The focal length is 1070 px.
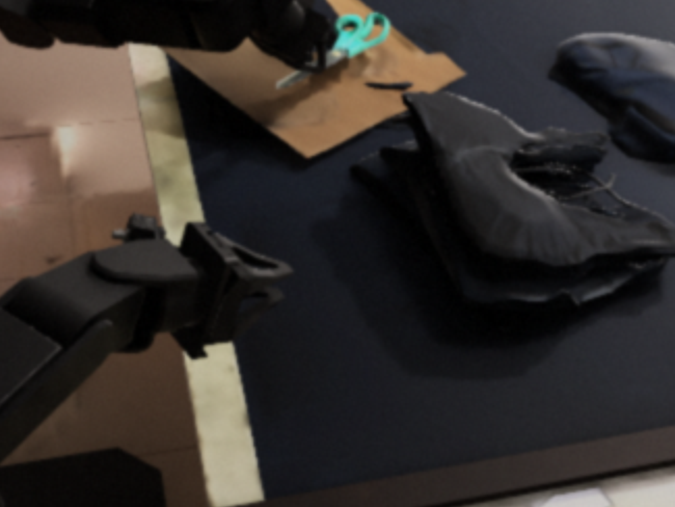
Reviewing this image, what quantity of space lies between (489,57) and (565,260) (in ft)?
1.69

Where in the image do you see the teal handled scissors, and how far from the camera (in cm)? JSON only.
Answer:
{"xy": [345, 44], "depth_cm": 141.2}

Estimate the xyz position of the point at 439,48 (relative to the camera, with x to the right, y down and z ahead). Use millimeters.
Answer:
(146, -294, 1537)

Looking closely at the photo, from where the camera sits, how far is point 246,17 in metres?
1.19

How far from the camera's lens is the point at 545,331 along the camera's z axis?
1101mm

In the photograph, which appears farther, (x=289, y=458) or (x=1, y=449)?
(x=289, y=458)

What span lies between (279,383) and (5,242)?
1.60 metres

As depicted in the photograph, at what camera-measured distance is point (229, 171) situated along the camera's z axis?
1292 mm

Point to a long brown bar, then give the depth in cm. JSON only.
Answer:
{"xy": [424, 493], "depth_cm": 92.7}

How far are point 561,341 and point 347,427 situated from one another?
249 millimetres

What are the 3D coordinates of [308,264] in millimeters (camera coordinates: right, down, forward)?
(-32, 12, 1166)

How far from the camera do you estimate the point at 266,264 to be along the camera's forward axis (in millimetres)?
947

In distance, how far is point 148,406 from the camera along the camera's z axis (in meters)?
2.10

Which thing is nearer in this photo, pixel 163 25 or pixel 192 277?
pixel 192 277

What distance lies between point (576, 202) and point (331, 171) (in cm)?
29.4

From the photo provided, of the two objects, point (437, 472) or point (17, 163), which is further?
point (17, 163)

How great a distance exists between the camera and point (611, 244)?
1.13 meters

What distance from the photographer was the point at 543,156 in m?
1.27

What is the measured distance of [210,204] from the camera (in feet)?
4.07
